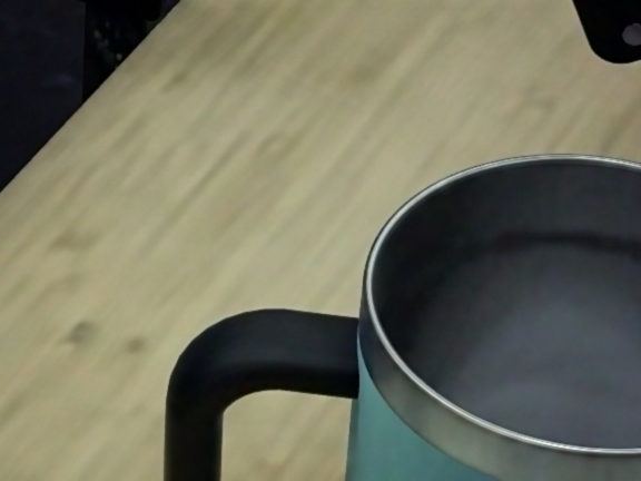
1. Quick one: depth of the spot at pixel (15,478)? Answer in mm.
711 mm
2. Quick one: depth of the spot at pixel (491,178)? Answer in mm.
628 mm
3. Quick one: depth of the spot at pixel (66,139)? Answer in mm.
808 mm
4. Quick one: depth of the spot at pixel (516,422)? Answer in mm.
675 mm
